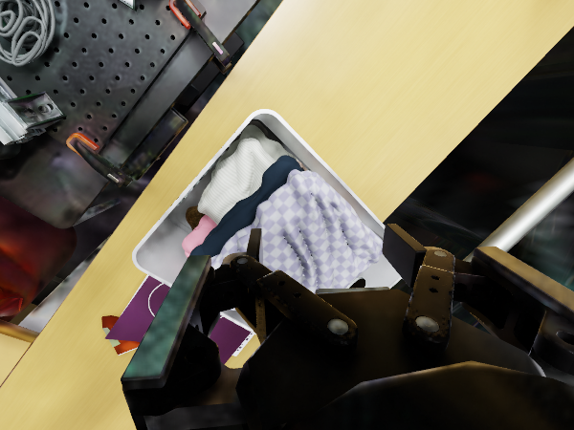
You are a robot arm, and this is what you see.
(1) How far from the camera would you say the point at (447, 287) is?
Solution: 3.5 inches.
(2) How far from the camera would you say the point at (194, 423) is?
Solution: 2.6 inches.
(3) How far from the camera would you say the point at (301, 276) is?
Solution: 15.0 inches.
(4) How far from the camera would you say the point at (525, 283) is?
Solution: 3.7 inches.
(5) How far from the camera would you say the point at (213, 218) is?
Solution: 15.3 inches.
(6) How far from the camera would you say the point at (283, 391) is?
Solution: 2.4 inches.
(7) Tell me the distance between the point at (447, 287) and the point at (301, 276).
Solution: Just about 11.9 inches.
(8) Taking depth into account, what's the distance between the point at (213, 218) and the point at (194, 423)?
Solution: Straight line: 13.3 inches.
